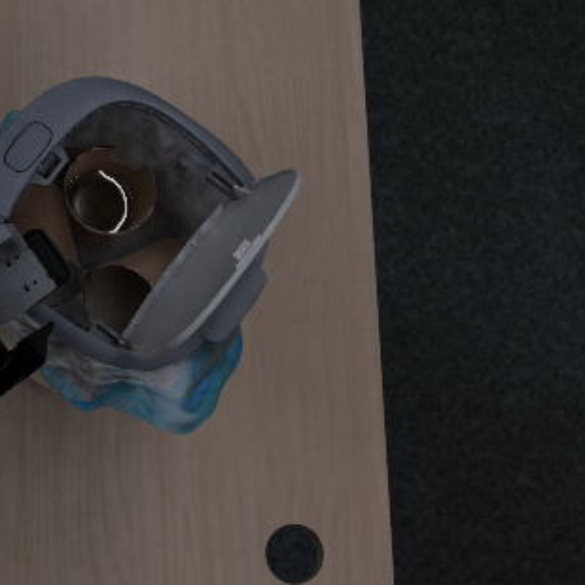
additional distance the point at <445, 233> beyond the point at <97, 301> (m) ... 0.90
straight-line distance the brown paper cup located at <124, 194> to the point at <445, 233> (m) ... 0.92
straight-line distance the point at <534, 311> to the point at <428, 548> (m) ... 0.32
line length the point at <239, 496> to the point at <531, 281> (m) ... 0.89
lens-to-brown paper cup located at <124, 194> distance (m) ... 1.71
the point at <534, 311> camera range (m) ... 2.58
